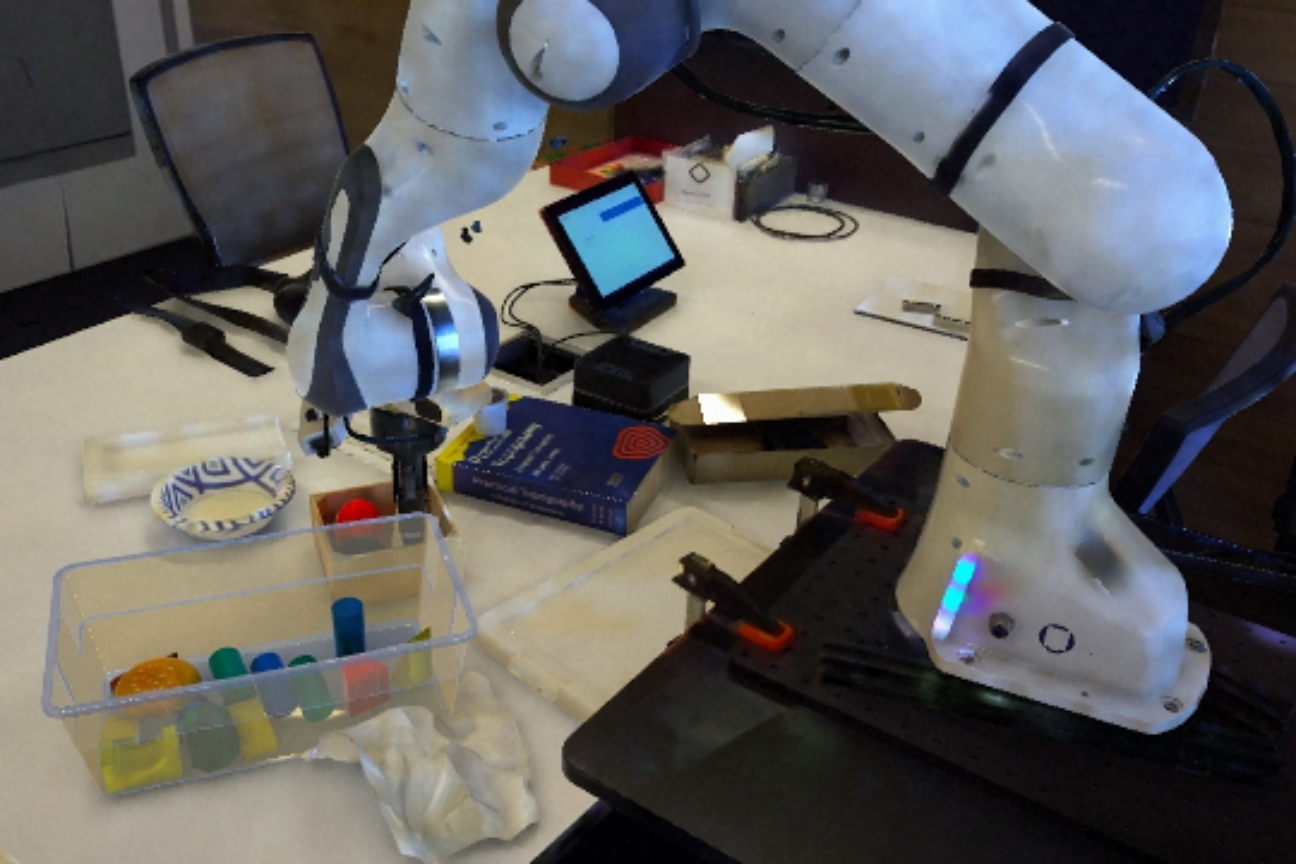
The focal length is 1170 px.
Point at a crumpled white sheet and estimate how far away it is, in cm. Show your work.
Location: (426, 783)
Edge pixels: (394, 708), (455, 851)
Apparent span = sqrt((455 - 394)^2 + (851 - 708)^2) = 155 px
Actual span: about 12.5 cm
Distance from the camera = focal length * actual span / apparent span = 1170 * 12.5 / 155 = 94.4 cm
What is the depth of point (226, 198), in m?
2.226
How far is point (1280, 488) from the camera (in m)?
2.405
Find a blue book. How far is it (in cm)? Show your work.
Location: (553, 466)
Edge pixels: (458, 434), (664, 486)
Apparent span = sqrt((664 - 458)^2 + (486 - 434)^2) = 212 px
Actual span: about 25.5 cm
Distance from the camera = focal length * actual span / apparent span = 1170 * 25.5 / 212 = 140.7 cm
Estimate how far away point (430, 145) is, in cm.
81.3
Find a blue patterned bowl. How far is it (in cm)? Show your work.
Location: (229, 486)
Edge pixels: (151, 498), (292, 498)
Apparent span = 292 - 151 = 141 px
Actual span: about 14.9 cm
Distance from the camera = focal length * actual span / apparent span = 1170 * 14.9 / 141 = 123.6 cm
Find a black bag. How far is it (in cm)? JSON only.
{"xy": [243, 277], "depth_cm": 188.4}
